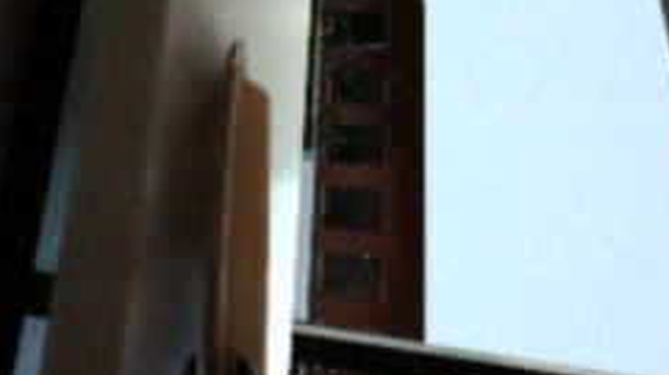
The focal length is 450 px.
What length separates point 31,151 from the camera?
3.219 feet

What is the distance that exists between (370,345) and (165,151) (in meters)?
0.852

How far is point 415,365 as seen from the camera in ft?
3.156

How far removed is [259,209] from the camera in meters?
0.161

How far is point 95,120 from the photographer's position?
0.157 metres

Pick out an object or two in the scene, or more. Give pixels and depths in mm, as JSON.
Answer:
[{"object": "light brown plate", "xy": [251, 112], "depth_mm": 182}]

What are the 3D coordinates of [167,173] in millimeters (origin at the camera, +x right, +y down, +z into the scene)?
(-72, -5, 181)

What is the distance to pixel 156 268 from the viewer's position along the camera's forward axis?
0.177 m

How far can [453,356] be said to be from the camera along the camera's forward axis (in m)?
0.966

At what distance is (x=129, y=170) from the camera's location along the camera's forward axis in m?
0.156

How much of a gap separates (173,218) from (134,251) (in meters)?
0.039

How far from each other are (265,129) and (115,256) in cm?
7.6

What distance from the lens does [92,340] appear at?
0.488 feet

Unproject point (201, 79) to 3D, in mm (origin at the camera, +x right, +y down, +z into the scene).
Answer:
(-70, -55, 217)
